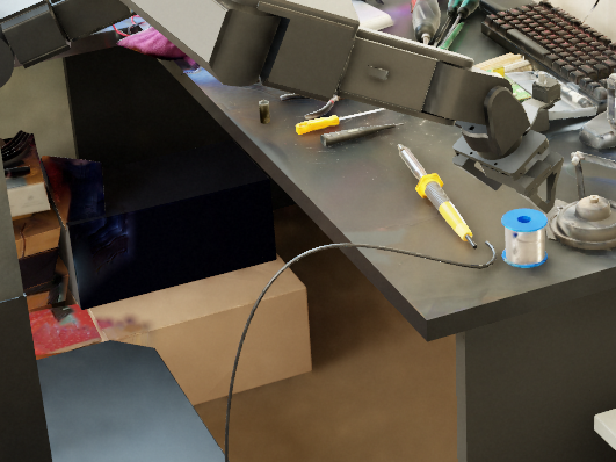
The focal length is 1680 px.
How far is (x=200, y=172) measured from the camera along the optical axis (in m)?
3.19

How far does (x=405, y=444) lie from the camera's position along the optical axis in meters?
3.02

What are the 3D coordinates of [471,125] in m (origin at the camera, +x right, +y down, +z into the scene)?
(0.189, -0.121, 1.937)

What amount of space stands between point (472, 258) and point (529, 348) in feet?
0.43

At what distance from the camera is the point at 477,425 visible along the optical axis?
2.10m

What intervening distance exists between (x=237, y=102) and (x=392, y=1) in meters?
0.46

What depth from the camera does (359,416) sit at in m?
3.10

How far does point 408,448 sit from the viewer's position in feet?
9.85

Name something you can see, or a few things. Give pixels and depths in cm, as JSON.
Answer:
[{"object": "soldering iron", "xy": [447, 208], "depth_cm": 216.7}, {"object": "round metal stand", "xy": [564, 223], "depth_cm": 210.7}, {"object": "solder spool", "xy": [520, 248], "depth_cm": 205.4}]

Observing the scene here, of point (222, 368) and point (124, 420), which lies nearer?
point (124, 420)

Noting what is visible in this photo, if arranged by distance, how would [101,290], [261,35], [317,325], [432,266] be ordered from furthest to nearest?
[317,325] → [101,290] → [432,266] → [261,35]

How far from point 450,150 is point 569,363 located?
15.49 inches

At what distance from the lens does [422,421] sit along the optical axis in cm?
307.1

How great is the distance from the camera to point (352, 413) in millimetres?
3106

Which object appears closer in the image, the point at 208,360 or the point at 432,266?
the point at 432,266

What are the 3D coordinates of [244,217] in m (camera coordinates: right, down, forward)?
(-0.120, -0.025, 3.165)

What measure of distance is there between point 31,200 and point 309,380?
63.6cm

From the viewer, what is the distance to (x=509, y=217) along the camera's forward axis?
6.779ft
